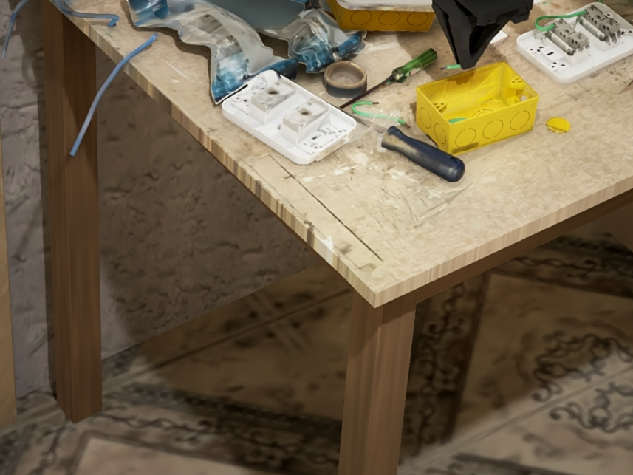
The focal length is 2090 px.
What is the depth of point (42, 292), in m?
2.70
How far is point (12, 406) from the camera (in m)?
2.73
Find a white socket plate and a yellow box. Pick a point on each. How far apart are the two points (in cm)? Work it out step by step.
White socket plate: pixel (294, 132), depth ~ 203.9 cm
Yellow box: pixel (483, 85), depth ~ 210.7 cm
Gap in the image plane ~ 19.4 cm
Depth gap = 210.7 - 203.9 = 6.8 cm
Straight-line distance = sqrt(gap in the image plane**2 + depth gap**2) = sqrt(19.4**2 + 6.8**2) = 20.6 cm
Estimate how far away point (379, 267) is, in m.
1.92
